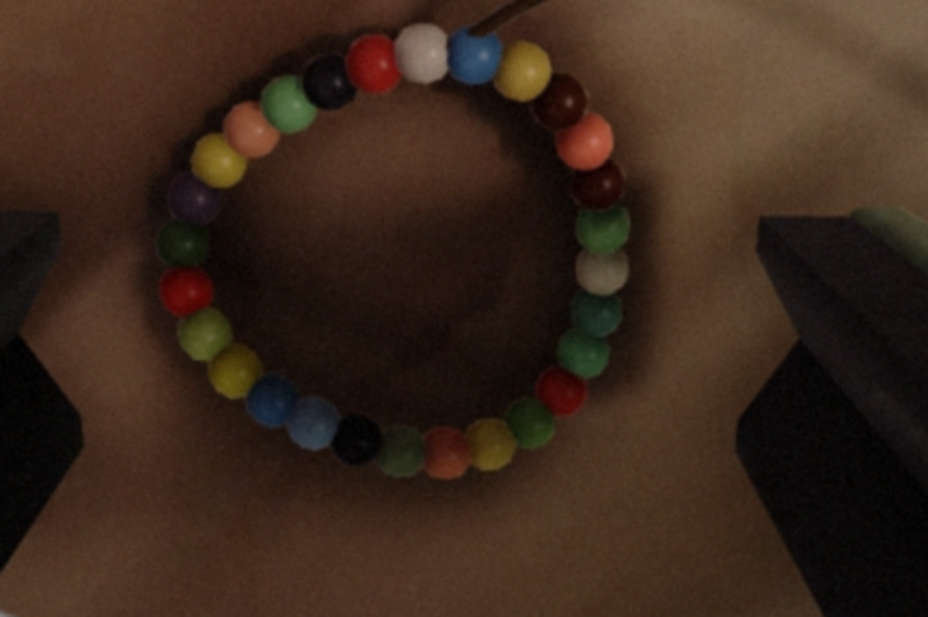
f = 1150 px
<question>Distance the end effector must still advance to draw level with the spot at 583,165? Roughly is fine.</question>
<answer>Roughly 0.01 meters</answer>
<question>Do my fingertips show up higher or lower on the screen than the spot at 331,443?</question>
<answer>Higher</answer>
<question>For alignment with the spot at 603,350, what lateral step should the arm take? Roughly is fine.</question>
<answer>Right: 0.02 meters</answer>
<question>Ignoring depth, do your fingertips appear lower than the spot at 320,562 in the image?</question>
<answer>No</answer>
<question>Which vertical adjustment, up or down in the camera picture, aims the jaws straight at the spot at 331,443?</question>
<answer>Down</answer>
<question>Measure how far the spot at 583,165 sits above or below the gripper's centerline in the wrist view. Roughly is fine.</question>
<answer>Up: 0.01 meters</answer>
